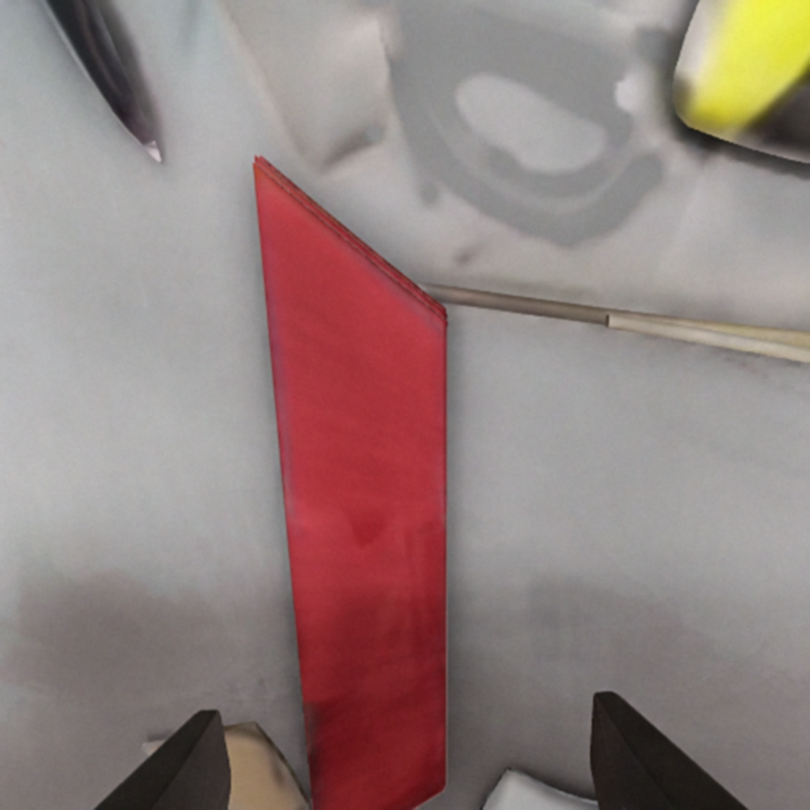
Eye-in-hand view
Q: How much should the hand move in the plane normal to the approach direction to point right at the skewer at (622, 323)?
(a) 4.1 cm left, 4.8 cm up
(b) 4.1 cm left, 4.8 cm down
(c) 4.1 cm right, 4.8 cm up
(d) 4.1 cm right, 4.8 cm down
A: (c)
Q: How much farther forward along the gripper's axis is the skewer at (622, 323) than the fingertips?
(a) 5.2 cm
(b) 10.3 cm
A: (a)
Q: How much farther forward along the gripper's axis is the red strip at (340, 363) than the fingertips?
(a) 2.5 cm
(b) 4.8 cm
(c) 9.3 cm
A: (b)
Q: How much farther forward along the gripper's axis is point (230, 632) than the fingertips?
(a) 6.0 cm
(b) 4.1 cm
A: (a)
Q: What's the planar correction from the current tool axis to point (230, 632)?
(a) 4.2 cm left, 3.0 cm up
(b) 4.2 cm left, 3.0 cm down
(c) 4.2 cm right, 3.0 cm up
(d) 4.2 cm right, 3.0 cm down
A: (b)
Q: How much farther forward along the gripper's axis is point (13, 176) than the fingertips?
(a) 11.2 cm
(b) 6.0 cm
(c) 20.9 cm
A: (b)
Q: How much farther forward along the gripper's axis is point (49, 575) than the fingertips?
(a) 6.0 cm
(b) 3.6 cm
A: (a)
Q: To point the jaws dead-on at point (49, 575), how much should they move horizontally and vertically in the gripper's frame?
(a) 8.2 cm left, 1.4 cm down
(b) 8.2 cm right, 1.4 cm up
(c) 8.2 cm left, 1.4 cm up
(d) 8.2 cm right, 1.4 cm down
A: (a)
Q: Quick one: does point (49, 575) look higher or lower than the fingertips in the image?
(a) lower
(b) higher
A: (b)
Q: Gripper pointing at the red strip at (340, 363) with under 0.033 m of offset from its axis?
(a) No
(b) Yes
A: (a)
